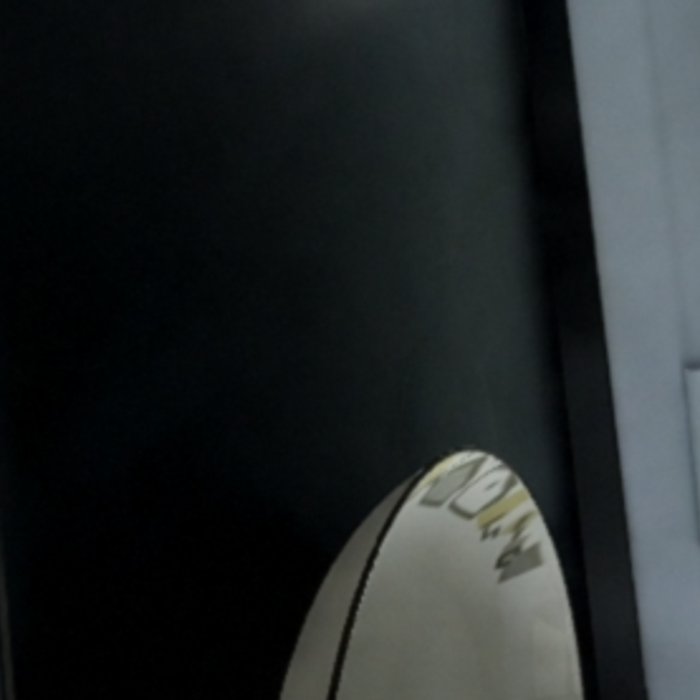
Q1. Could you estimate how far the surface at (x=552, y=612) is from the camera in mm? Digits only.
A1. 257

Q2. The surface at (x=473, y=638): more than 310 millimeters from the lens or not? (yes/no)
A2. no

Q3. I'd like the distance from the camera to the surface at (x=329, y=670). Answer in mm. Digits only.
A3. 117

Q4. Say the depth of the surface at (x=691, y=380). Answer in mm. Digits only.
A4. 523

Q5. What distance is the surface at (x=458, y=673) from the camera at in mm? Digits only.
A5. 227

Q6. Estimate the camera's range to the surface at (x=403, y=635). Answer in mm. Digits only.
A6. 198

